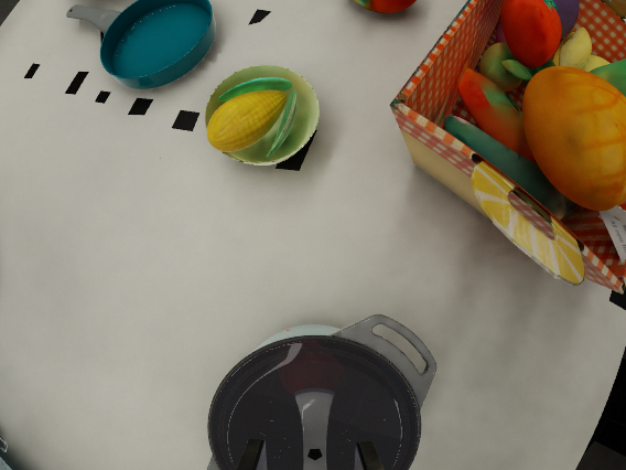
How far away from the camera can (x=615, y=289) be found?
0.149 meters

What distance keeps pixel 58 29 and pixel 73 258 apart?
11.64 inches

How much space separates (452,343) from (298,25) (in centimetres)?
30.3

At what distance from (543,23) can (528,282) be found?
7.96 inches

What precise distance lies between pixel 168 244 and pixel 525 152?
29.5 cm

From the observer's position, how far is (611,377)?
0.747 feet

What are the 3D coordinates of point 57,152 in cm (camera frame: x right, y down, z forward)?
(-24.5, -7.9, 25.6)

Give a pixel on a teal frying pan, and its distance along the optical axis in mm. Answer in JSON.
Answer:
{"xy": [160, 35], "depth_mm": 270}

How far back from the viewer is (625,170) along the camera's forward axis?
0.414 feet

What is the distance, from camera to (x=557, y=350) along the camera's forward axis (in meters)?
0.233

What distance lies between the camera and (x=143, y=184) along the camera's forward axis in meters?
0.251

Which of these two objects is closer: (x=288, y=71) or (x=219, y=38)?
(x=288, y=71)

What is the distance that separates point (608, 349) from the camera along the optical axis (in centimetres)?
23.2

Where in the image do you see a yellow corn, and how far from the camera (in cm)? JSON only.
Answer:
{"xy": [259, 110], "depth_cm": 19.9}

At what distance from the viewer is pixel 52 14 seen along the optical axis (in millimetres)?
284

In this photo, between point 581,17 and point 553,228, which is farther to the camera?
point 581,17

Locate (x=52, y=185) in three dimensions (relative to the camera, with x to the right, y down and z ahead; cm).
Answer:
(-24.5, -4.6, 25.1)

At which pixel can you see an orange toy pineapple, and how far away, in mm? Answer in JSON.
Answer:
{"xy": [567, 118], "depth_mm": 140}

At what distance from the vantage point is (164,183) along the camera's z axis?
0.824 feet

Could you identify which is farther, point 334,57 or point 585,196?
point 334,57

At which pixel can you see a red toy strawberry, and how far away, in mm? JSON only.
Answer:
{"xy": [520, 10], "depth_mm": 167}
